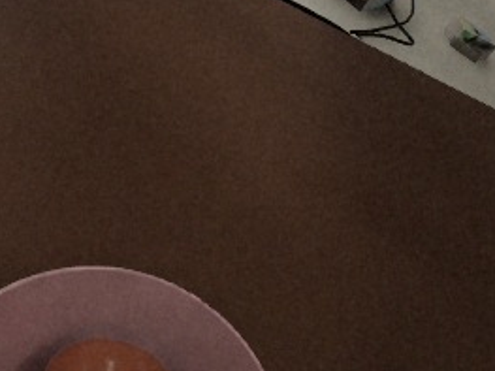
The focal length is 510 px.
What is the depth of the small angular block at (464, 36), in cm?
72.2
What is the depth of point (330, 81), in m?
0.483
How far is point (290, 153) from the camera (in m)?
0.378
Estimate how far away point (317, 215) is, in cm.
34.6
